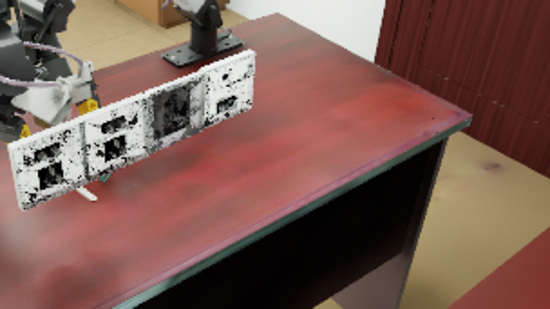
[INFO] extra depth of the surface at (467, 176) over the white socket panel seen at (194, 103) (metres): 1.73
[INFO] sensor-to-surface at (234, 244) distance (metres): 1.15
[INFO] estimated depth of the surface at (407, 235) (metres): 1.74
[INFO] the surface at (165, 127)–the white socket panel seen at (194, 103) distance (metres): 0.05
